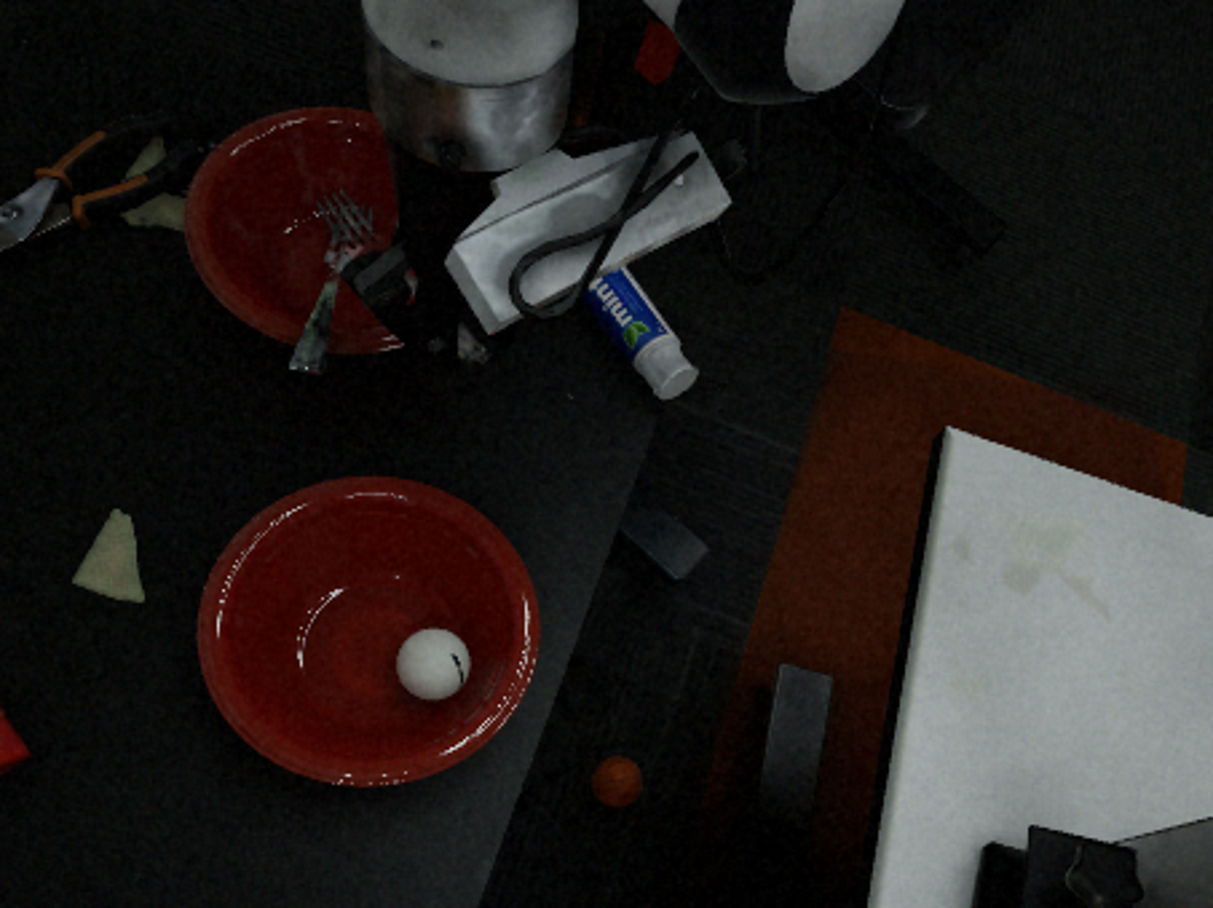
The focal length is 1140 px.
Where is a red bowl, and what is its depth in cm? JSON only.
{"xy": [336, 708], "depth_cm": 63.8}
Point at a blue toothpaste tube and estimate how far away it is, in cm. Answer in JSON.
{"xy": [643, 333], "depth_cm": 73.5}
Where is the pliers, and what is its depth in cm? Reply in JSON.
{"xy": [30, 223], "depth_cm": 67.6}
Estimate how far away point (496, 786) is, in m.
0.649
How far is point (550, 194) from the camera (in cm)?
49.4
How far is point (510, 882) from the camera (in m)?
1.342
